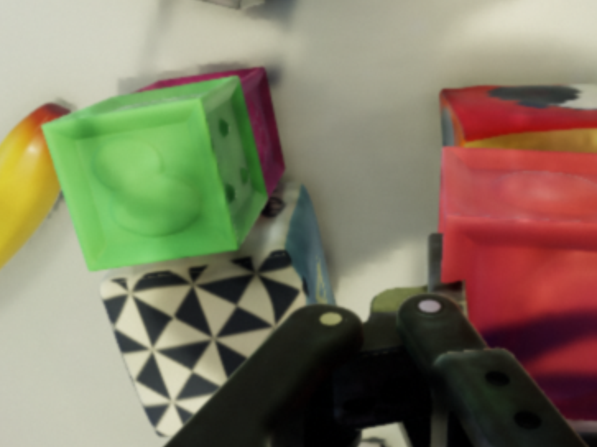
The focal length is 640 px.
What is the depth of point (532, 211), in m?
0.14
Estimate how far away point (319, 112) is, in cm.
31.3
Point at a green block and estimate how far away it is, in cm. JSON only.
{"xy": [178, 201], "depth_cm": 21.5}
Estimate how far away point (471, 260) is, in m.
0.13
